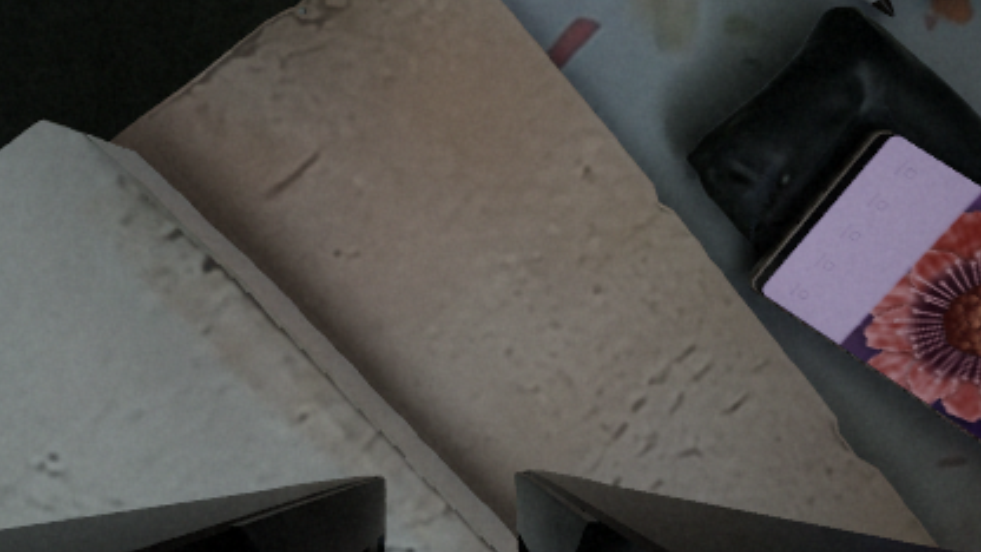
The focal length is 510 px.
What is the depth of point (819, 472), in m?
0.175
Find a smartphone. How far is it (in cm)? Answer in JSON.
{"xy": [927, 300], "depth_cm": 18.0}
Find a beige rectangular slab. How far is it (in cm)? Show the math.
Position in the image: (406, 64)
Opposite edges: (415, 433), (676, 216)
Span in pixels = sqrt((676 - 415)^2 + (433 - 216)^2) = 339 px
Physical span: about 11.5 cm
Depth = focal length * physical span / span in pixels = 510 * 11.5 / 339 = 17.3 cm
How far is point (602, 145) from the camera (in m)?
0.176
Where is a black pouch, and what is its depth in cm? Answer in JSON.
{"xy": [885, 86], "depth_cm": 17.6}
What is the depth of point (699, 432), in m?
0.173
